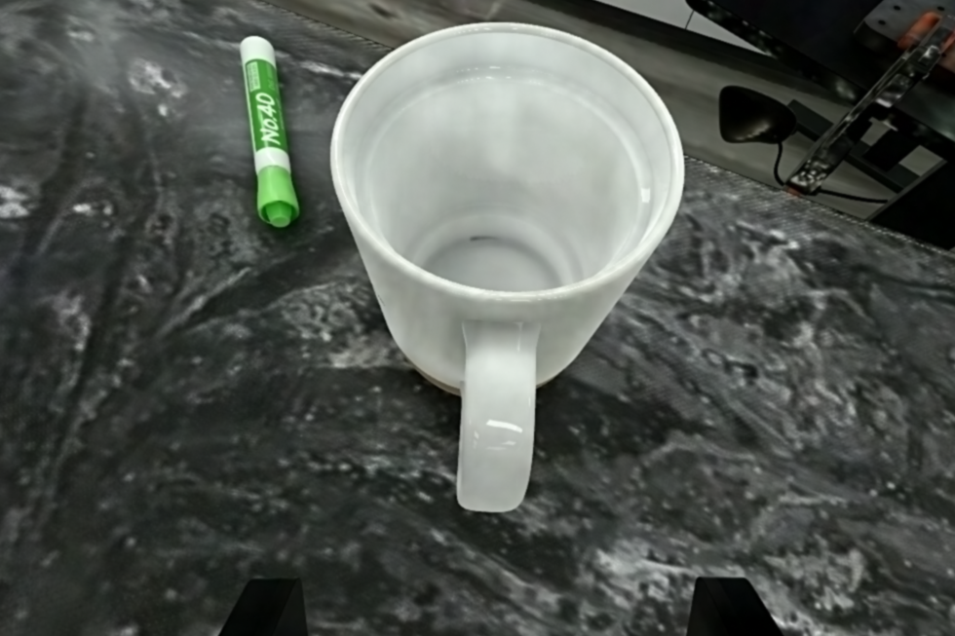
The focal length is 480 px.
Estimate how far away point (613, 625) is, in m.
0.18
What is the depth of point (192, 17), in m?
0.30
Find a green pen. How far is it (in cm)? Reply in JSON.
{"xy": [276, 143], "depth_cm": 24.2}
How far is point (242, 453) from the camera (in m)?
0.20
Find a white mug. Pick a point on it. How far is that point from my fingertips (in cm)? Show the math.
Where the fingertips would meet: at (492, 597), depth ≈ 8.1 cm
White mug: at (458, 132), depth ≈ 16.3 cm
Forward = object depth − fingertip depth = 16.3 − 8.1 = 8.2 cm
Right of the fingertips ≈ -0.8 cm
Down from the fingertips ≈ -11.0 cm
Total distance = √(forward² + right² + down²) = √(8.2² + (-0.8)² + (-11.0)²) = 13.7 cm
